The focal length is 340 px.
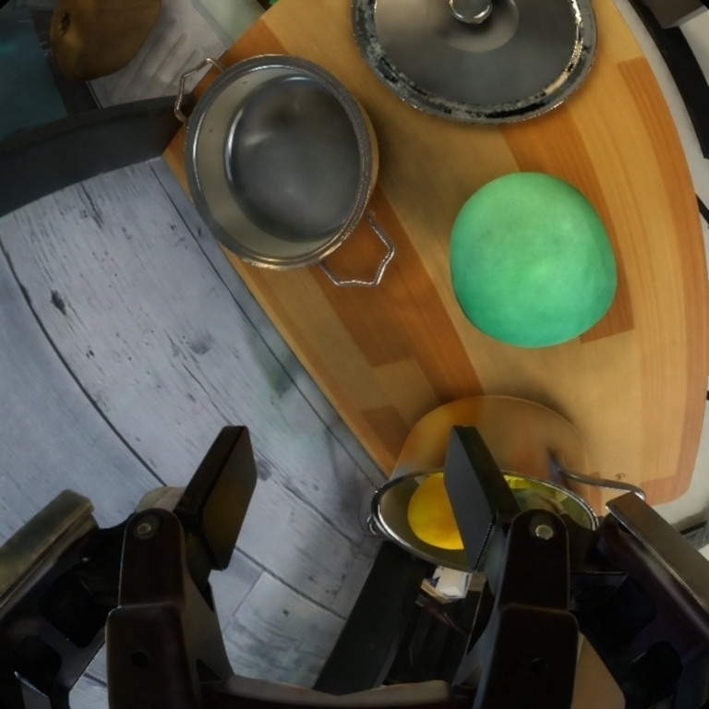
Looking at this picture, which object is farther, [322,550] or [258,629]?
[322,550]

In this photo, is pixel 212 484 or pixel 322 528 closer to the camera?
pixel 212 484

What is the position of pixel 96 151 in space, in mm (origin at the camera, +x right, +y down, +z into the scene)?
(-132, -103, 117)

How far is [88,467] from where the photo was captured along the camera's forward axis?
0.11 metres

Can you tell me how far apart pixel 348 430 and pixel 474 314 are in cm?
17.3

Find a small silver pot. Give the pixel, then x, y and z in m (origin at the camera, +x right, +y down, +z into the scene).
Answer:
(318, 157), at (-0.017, -0.094, 0.143)

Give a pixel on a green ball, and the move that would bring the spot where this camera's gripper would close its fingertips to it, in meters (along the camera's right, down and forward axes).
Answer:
(527,241), offset (0.047, -0.056, -0.025)

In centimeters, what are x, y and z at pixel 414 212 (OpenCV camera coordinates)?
(2.7, -6.4, 14.4)

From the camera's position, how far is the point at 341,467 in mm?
237

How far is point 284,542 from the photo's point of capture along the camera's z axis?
0.600 ft

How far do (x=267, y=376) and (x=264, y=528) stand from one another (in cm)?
9.3

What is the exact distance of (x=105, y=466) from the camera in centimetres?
11.9

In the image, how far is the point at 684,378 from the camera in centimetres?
12.4

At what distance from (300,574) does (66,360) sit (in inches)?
7.10

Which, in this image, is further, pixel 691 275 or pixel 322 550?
pixel 322 550

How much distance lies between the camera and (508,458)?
13.9 centimetres

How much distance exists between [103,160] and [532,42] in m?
0.21

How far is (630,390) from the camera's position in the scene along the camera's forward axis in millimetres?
144

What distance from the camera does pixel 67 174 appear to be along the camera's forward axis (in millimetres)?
113
